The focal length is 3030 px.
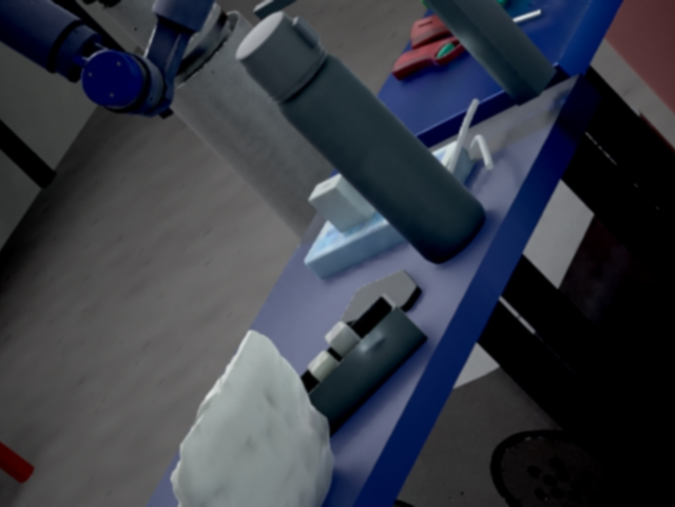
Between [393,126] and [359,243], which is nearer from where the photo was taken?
[393,126]

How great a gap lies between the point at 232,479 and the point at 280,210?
1.45 m

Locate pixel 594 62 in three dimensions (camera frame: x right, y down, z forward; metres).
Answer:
(0.471, -0.349, 5.559)

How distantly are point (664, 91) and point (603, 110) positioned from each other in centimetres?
109.8

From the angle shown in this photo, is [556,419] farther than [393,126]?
Yes

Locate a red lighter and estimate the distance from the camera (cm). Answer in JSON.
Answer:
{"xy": [447, 45], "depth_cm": 359.0}

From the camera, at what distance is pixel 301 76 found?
3.09 m

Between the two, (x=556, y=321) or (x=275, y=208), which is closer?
(x=556, y=321)

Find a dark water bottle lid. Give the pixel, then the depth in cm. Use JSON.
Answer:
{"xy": [269, 60], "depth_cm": 307.8}

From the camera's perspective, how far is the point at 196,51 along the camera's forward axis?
13.622ft

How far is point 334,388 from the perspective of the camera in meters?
3.06

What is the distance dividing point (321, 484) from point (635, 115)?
67.2 centimetres

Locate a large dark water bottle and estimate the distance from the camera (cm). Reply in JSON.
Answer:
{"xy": [366, 130], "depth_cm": 311.1}

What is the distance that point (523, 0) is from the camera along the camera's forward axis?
3545 millimetres

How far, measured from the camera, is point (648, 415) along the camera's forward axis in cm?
368.1

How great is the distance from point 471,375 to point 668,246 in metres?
0.75

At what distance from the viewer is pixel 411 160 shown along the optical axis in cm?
313.4

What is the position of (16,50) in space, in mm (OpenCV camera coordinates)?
(-382, -242, 3610)

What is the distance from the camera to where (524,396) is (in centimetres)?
403.3

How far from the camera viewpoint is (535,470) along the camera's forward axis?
4.20 metres
